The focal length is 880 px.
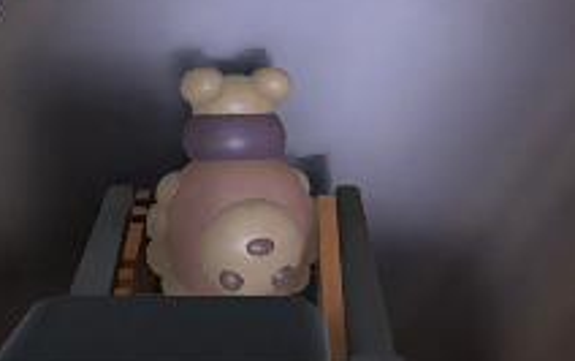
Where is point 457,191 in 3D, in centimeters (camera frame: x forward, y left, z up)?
(17.0, -3.3, -0.2)

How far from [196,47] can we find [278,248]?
45mm

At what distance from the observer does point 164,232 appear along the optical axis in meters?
0.139

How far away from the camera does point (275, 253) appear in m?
0.135

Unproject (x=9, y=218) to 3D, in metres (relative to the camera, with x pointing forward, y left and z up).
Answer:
(0.163, 0.051, -0.007)

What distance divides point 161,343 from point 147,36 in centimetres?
10.4

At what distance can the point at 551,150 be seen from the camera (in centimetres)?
17.0

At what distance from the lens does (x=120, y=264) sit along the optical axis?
0.445 feet

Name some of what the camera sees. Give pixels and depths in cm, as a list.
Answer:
- lion toy (212, 223): 13.4 cm

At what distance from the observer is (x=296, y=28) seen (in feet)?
0.523

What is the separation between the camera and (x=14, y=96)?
15.8 centimetres

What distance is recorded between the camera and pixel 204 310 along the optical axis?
0.220 ft

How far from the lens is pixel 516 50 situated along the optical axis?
0.539 feet
